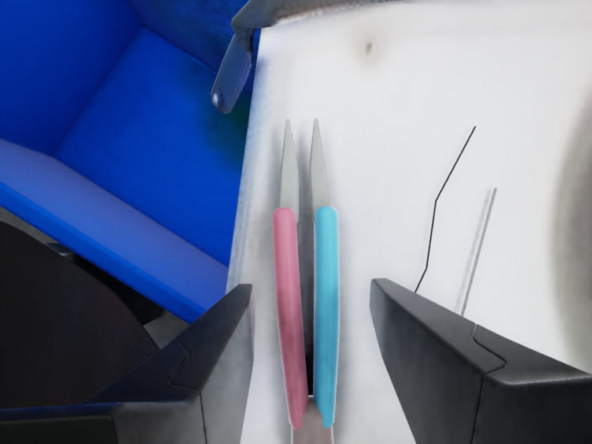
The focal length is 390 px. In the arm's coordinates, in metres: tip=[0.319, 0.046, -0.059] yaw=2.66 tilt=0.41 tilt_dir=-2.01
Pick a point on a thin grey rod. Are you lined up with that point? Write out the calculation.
Thin grey rod: at (489, 210)
Spot straight below the gripper: (308, 292)
Gap right in the image ≈ 0.060 m
Gap up in the image ≈ 0.025 m
Image right, in the arm's axes = (cos(yaw), sin(yaw)) = (cos(2.66), sin(2.66)) = (-0.886, 0.463)
Image up, in the arm's axes = (-sin(yaw), cos(yaw)) = (-0.463, -0.886)
Move = gap right · image right + gap up · image up = 0.060 · (-0.886, 0.463) + 0.025 · (-0.463, -0.886) = (-0.065, 0.006) m
Target = tip + move = (0.319, 0.046) + (-0.065, 0.006) = (0.254, 0.052) m
Length of the move = √((-0.065)² + 0.006²) = 0.065 m
Lined up (within 0.02 m)? 0.065 ≥ 0.02, so no
